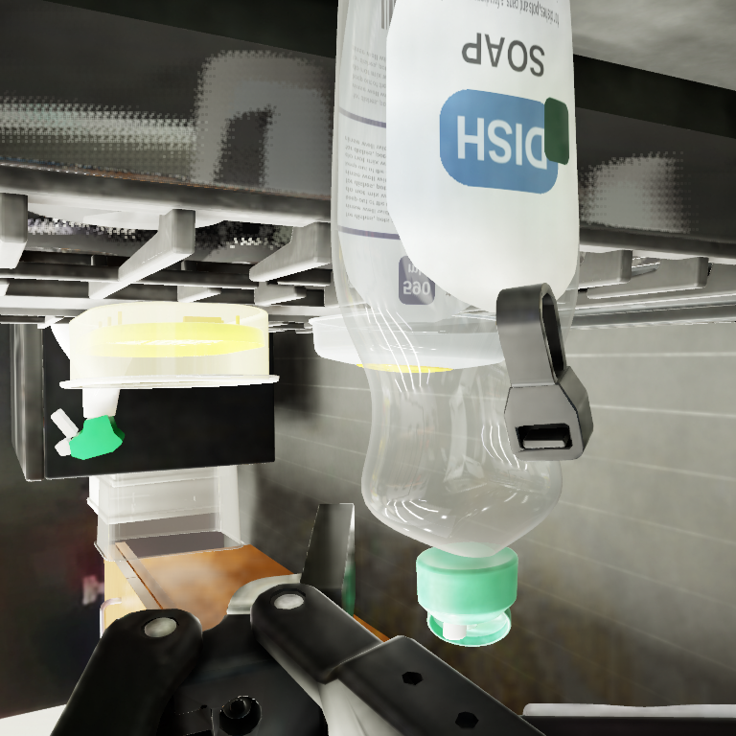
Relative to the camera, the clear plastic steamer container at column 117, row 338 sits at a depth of 61.4 cm.
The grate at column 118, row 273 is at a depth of 39.4 cm.
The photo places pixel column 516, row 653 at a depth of 80.9 cm.
